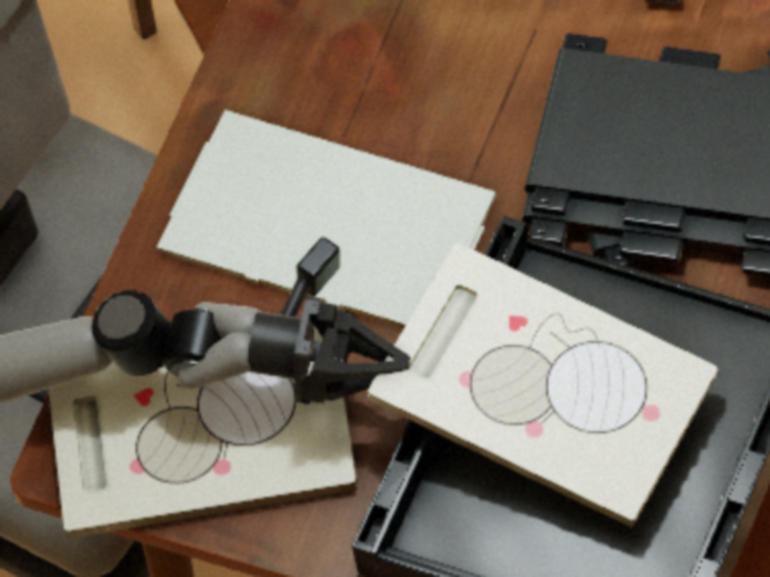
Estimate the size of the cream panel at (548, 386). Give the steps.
Actual size ~ 27.3 cm
Edge pixels: (410, 319), (675, 447)
Size in pixels = sqrt((675 - 410)**2 + (447 - 319)**2) = 294 px
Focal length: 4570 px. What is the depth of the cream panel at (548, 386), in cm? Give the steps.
Distance = focal length * actual size / size in pixels = 4570 * 27.3 / 294 = 424.4 cm
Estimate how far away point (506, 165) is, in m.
4.415
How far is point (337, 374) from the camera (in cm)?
417.2
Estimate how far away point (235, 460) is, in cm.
426.2
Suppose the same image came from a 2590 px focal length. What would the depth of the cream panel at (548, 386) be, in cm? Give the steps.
Distance = focal length * actual size / size in pixels = 2590 * 27.3 / 294 = 240.5 cm
